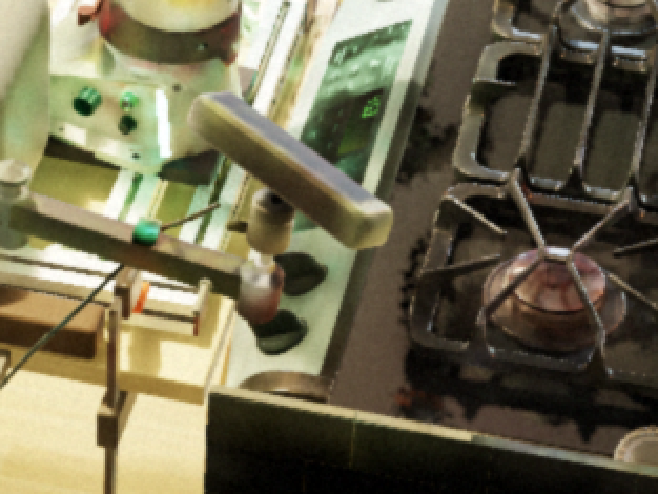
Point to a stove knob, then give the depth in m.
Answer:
[270,343], 2.652 m

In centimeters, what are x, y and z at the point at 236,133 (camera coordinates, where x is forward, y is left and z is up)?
(220.5, 6.6, 8.1)

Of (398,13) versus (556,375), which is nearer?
(556,375)

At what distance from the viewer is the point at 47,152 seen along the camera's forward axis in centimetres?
289.9

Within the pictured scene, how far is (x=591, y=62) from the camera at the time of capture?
290.7cm

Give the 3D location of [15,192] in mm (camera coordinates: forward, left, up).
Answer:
(2278, 230, 40)

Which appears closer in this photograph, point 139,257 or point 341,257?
point 139,257

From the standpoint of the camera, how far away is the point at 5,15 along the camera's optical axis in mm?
2738

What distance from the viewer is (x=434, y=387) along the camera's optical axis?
2600mm

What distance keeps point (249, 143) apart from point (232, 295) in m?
0.128

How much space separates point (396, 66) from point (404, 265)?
0.960 ft

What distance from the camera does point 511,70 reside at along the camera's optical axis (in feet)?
9.632

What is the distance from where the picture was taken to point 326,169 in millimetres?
2183

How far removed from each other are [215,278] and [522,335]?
0.464 metres

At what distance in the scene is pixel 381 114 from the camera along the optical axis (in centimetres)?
288.2

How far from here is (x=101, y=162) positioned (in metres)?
2.891

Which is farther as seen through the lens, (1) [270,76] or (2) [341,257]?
(1) [270,76]

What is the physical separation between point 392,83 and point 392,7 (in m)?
0.142
